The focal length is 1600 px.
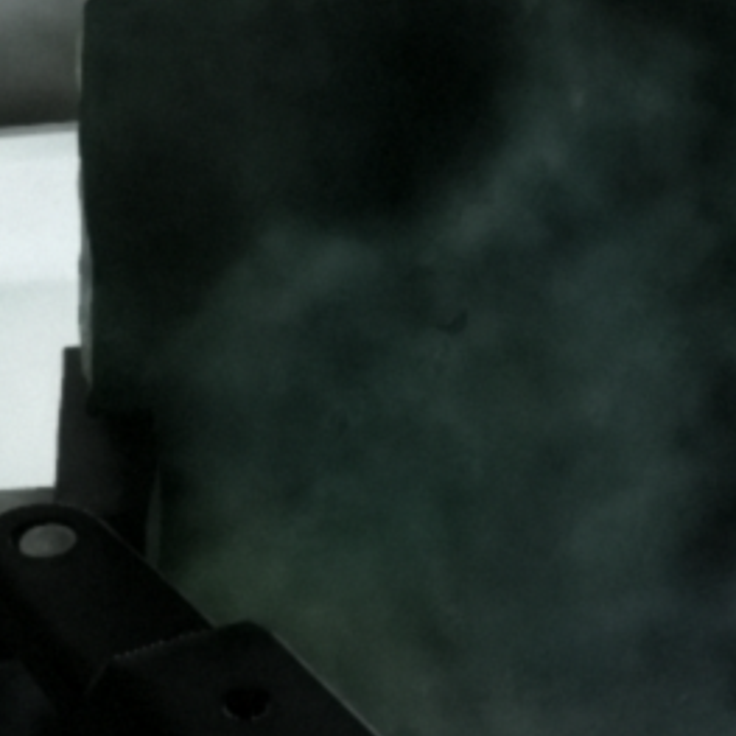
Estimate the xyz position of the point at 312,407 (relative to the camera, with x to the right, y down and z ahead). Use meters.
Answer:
(-0.005, 0.004, 0.149)

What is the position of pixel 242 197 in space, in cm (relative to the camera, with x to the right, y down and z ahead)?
(-1.1, -1.5, 14.2)

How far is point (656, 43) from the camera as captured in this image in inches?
5.77

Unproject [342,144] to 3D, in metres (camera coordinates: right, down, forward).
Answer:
(-0.002, -0.020, 0.144)

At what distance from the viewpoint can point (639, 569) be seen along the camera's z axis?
0.517 ft

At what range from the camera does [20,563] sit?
115mm

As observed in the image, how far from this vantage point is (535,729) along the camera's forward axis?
159mm

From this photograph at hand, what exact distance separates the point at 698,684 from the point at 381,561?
3.4 cm

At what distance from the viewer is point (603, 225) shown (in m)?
0.15

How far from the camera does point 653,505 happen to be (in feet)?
0.51

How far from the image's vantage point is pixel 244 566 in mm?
152

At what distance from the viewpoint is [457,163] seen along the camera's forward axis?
14.7 centimetres

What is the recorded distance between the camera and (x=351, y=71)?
14.2 cm
